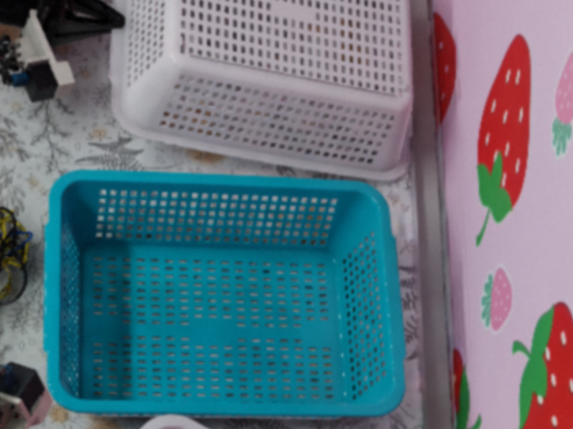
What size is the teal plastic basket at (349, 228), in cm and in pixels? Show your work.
Physical size ~ 36.1 cm
Edge pixels: (43, 292), (401, 297)
Apparent size = sqrt((401 - 43)**2 + (297 - 292)**2) = 358 px
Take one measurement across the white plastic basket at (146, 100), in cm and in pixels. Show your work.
Physical size ~ 32.1 cm
Edge pixels: (125, 20), (412, 74)
Apparent size = sqrt((412 - 125)**2 + (74 - 20)**2) = 292 px
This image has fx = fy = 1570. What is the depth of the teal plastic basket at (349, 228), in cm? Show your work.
Distance = focal length * physical size / apparent size = 1570 * 36.1 / 358 = 158.3 cm
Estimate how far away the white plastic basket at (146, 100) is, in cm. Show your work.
Distance = focal length * physical size / apparent size = 1570 * 32.1 / 292 = 172.6 cm
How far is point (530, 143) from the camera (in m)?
1.536
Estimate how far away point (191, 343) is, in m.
1.656
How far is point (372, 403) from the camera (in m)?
1.585
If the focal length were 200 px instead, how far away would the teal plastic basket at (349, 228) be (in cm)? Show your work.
Distance = focal length * physical size / apparent size = 200 * 36.1 / 358 = 20.2 cm
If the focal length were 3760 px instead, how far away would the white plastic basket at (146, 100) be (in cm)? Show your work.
Distance = focal length * physical size / apparent size = 3760 * 32.1 / 292 = 413.3 cm
